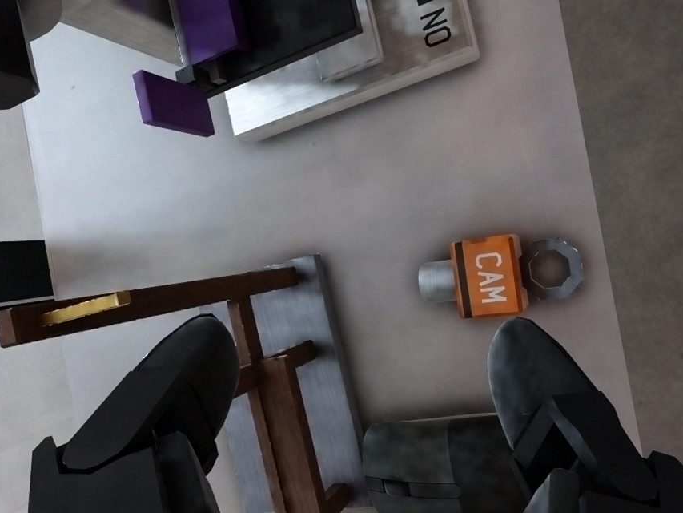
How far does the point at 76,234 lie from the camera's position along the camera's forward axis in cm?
43.4

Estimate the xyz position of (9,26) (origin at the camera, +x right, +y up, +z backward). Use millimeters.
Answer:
(-105, 73, -178)

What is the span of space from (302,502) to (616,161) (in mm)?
860

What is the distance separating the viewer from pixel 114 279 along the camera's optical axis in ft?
1.380

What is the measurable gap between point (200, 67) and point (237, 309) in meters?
0.117

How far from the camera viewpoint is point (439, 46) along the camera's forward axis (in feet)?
0.930

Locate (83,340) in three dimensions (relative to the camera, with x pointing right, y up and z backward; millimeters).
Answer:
(-201, -65, -438)

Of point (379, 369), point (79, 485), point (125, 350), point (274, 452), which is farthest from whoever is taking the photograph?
point (125, 350)

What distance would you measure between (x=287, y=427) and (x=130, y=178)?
230 millimetres

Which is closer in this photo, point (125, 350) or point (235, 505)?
point (235, 505)

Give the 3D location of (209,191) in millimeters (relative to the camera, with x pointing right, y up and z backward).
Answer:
(-90, 44, -379)

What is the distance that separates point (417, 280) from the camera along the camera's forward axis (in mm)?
321

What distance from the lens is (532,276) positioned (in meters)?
0.294

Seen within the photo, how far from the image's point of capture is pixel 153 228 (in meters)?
0.402

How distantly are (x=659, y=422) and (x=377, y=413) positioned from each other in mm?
801

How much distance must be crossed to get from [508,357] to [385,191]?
200mm

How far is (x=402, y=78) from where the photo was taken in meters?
0.298

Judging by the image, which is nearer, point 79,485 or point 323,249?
point 79,485

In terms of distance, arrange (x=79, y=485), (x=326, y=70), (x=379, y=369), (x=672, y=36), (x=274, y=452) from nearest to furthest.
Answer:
(x=79, y=485) < (x=274, y=452) < (x=326, y=70) < (x=379, y=369) < (x=672, y=36)

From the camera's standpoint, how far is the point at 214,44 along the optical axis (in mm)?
243

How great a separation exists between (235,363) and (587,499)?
3.38 inches

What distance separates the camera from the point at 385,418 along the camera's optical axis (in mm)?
334

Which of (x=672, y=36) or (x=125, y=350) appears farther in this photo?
(x=672, y=36)
